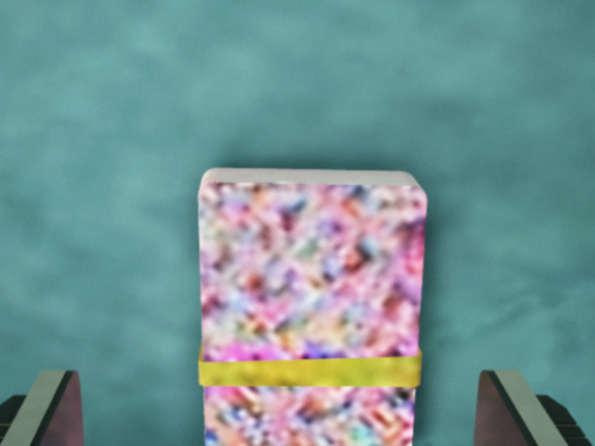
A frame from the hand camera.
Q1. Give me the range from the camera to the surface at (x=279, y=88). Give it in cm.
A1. 20.5

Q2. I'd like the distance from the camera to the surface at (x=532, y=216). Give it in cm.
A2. 21.8

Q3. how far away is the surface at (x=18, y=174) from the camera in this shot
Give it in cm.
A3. 20.8

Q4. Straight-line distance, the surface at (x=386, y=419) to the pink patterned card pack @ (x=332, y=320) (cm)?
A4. 3.3

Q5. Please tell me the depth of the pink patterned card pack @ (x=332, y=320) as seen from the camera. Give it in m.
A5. 0.208

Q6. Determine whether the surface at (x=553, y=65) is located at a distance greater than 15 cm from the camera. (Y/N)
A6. Y

